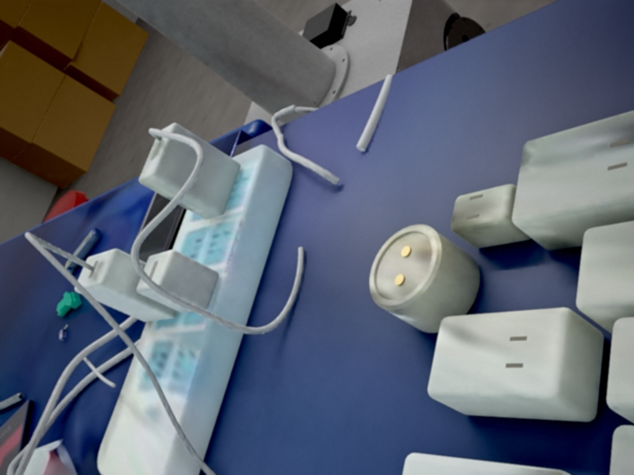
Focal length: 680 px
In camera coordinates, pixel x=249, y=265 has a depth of 44.5 centimetres.
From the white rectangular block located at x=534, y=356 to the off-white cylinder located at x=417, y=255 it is 8.0 centimetres.
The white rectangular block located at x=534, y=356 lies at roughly 23.5 centimetres from the camera.
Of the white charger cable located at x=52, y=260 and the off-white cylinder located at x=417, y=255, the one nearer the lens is the off-white cylinder.
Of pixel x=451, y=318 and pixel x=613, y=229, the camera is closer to pixel x=613, y=229.
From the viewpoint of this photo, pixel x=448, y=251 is 29.5 centimetres away.
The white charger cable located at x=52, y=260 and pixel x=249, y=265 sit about 12.5 centimetres from each other.
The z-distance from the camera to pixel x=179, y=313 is 45.6 centimetres.
